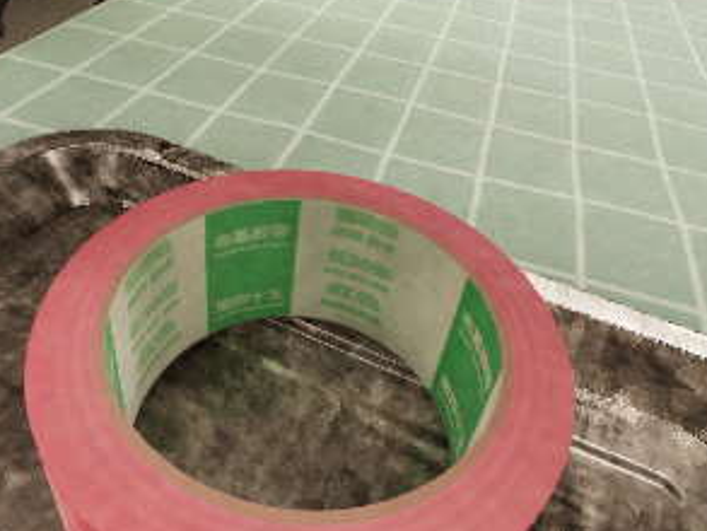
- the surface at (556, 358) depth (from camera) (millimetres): 121
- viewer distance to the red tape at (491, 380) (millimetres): 125
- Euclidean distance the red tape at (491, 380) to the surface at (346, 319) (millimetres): 57
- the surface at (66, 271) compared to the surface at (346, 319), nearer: surface at (66, 271)
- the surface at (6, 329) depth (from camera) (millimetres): 160
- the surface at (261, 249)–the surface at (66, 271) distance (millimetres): 50
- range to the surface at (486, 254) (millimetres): 140
